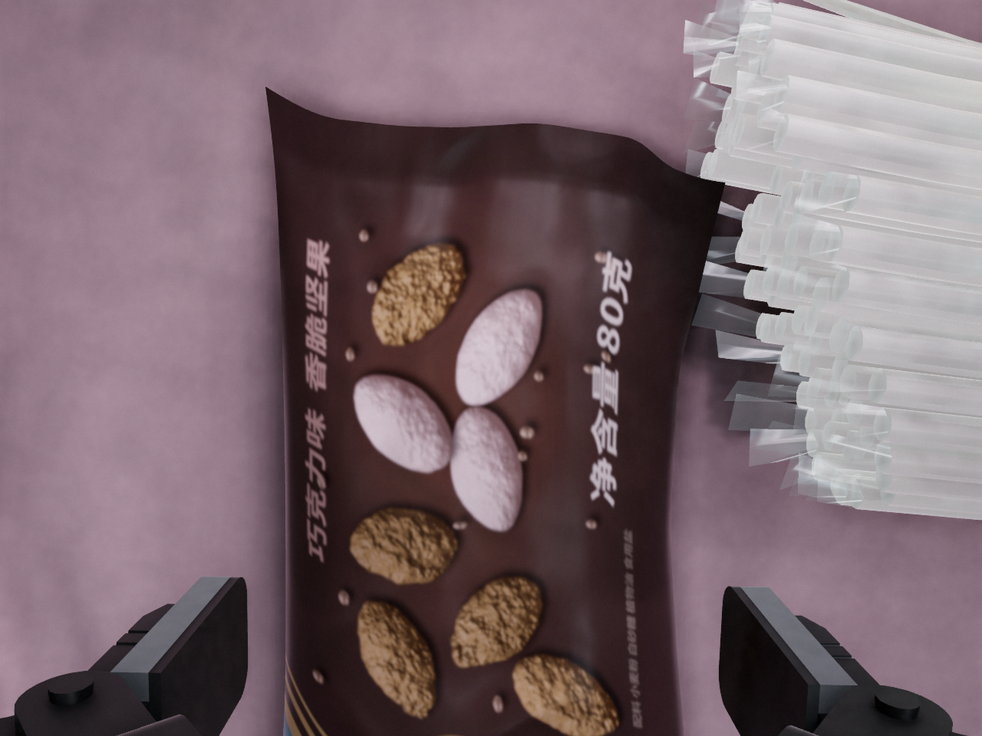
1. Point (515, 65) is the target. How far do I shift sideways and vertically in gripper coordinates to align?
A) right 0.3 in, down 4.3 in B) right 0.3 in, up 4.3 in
B)
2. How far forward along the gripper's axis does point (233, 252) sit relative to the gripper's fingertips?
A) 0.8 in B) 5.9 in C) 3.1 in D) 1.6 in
D)
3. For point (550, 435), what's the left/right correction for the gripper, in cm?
right 1.3 cm
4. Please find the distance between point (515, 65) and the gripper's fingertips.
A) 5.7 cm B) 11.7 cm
B)
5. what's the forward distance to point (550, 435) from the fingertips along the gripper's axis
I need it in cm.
1.1 cm
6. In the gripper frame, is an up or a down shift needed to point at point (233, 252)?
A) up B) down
A)
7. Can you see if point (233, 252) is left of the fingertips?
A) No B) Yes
B)
